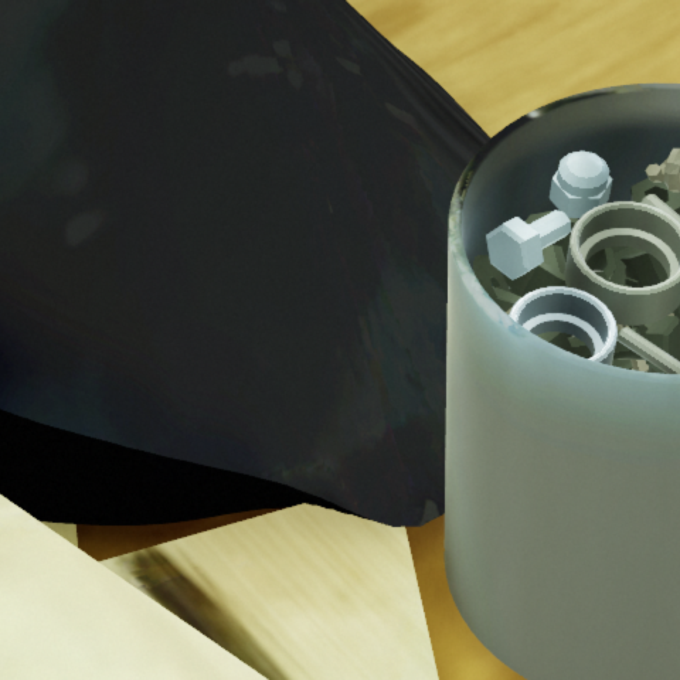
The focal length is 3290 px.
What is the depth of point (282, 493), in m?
0.85
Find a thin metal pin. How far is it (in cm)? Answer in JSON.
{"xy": [638, 344], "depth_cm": 78.2}
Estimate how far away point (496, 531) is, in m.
0.80
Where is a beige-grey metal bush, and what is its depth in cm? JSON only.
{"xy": [585, 234], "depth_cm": 79.8}
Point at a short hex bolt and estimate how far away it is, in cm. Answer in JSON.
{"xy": [513, 244], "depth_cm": 78.8}
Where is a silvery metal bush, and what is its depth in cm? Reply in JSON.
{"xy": [546, 310], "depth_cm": 78.3}
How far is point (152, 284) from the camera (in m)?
0.85
